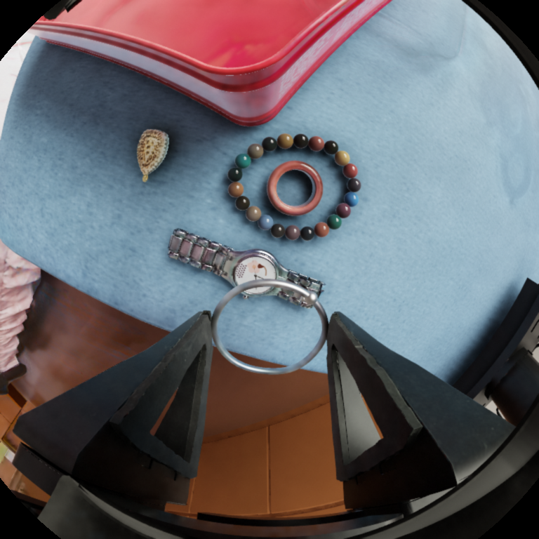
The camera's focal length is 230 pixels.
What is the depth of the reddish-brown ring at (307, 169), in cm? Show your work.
Physical size ~ 2.9 cm
Opposite edges: (266, 188), (323, 188)
Size in the image = 323 - 266 = 57 px
Distance from the camera = focal length * physical size / size in the image = 230 * 2.9 / 57 = 11.7 cm
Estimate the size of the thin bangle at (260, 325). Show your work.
Physical size ~ 4.9 cm
Opposite edges: (211, 317), (326, 336)
Size in the image = sqrt((326 - 211)**2 + (336 - 317)**2) = 117 px
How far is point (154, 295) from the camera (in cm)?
14.6
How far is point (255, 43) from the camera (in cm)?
8.5
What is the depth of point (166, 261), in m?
0.14
